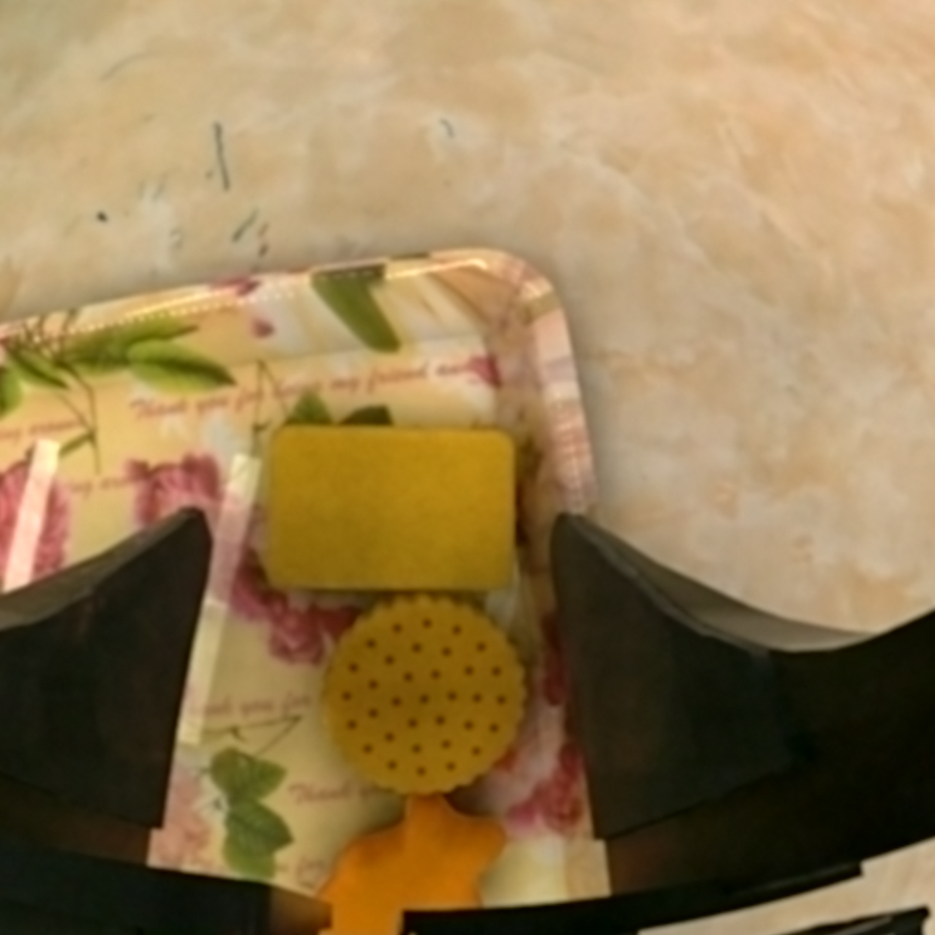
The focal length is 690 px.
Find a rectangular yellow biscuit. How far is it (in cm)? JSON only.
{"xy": [406, 496], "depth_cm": 15.6}
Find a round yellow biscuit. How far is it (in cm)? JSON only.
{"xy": [423, 680], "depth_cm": 14.9}
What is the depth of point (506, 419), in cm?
16.8
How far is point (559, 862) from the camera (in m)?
0.154
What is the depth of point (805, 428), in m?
0.177
